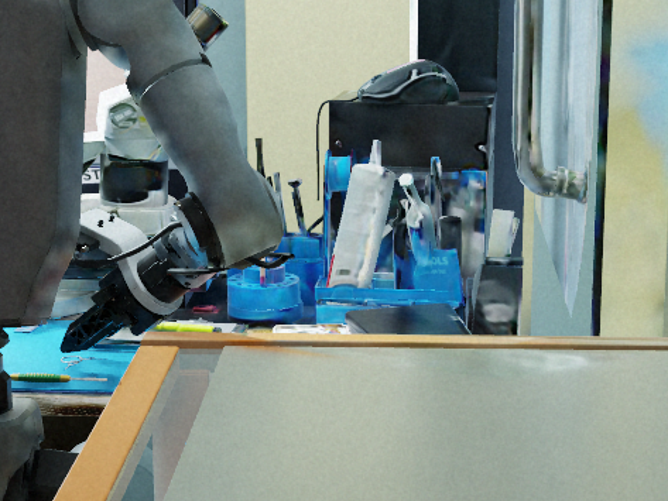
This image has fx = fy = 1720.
**what depth is the white glue tube @ (367, 198) at
(1) 2.8 metres
(2) 1.1 metres
(3) 1.7 metres**
(3) 1.7 metres

**How far away from the viewer does the dark grey mouse @ (404, 83) sit?
(1) 3.5 metres
(2) 1.8 metres
(3) 6.6 metres**
(2) 1.8 metres

**Can you tell me which is farther away, pixel (137, 130) or pixel (264, 349)?
(1) pixel (137, 130)
(2) pixel (264, 349)**
(1) pixel (137, 130)

**What's the camera depth reading for pixel (568, 116)?
(1) 1.2 metres
(2) 1.9 metres**
(2) 1.9 metres

